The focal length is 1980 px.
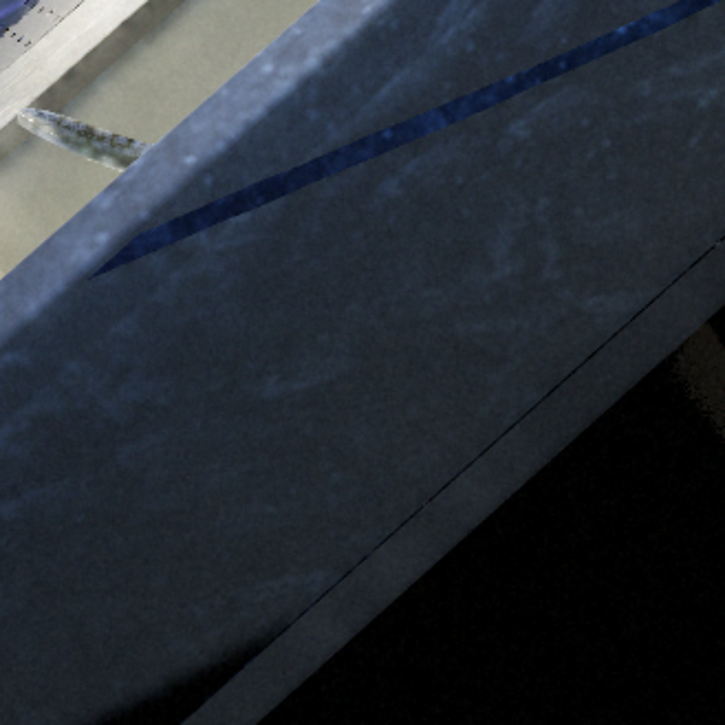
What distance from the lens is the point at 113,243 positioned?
41.6 cm

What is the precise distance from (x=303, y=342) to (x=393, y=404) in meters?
0.027

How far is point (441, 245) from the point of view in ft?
1.442

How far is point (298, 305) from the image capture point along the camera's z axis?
43.3 centimetres

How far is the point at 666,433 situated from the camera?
18.59 inches

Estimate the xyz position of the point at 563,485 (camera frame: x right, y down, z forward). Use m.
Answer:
(0.046, 0.028, 0.467)

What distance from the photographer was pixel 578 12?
0.433 meters

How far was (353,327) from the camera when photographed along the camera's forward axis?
0.438 metres

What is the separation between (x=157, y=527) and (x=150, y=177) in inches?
3.06

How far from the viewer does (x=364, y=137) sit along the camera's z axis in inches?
17.58

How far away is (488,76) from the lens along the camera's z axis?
0.431 meters

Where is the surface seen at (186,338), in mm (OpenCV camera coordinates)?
(-38, -5, 427)

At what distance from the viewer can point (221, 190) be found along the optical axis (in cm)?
41.9

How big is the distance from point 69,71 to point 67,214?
0.072 metres

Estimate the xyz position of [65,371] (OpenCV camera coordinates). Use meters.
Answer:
(-0.063, 0.002, 0.420)
